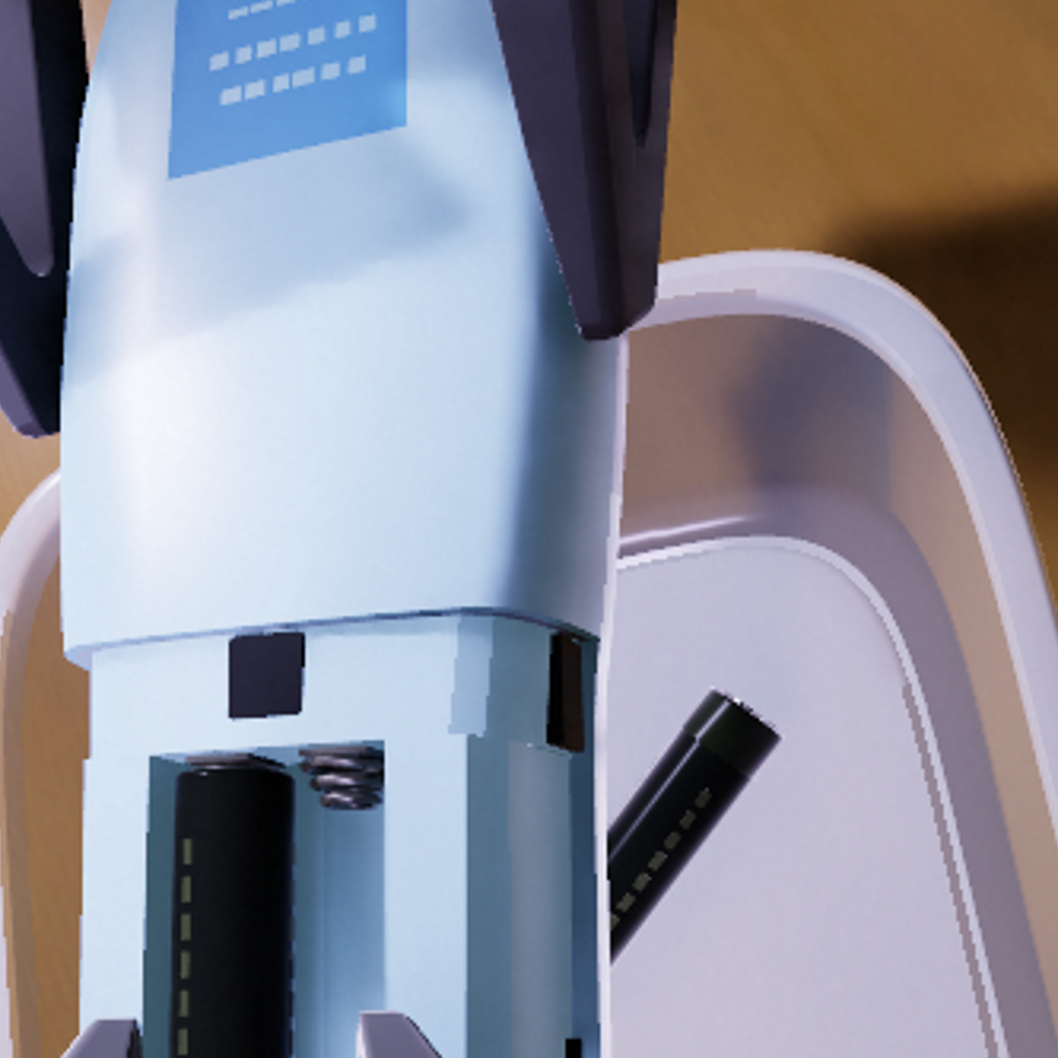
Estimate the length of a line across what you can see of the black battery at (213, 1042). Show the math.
Actual span: about 1.0 cm
Edge pixels: (169, 1042), (295, 1042)
Span in pixels = 295 - 169 = 126 px
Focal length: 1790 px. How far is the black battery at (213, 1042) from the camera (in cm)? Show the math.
Distance = focal length * actual span / span in pixels = 1790 * 1.0 / 126 = 14.2 cm
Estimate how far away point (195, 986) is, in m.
0.143
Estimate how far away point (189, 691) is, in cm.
15.0
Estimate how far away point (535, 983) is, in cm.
13.9
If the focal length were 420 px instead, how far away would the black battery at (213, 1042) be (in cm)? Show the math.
Distance = focal length * actual span / span in pixels = 420 * 1.0 / 126 = 3.3 cm
